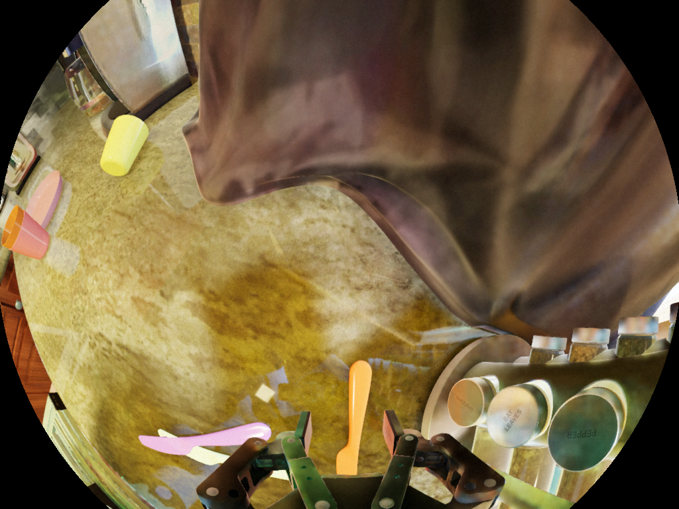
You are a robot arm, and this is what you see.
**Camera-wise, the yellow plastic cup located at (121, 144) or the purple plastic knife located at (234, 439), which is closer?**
The purple plastic knife

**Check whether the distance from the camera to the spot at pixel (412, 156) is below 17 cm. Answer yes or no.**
No

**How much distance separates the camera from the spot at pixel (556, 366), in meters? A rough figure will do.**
0.11 m

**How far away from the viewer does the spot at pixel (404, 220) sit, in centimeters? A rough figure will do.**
26 cm

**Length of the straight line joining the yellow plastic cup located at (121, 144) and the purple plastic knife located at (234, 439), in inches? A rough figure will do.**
17 in

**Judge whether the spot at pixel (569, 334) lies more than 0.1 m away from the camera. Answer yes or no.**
Yes

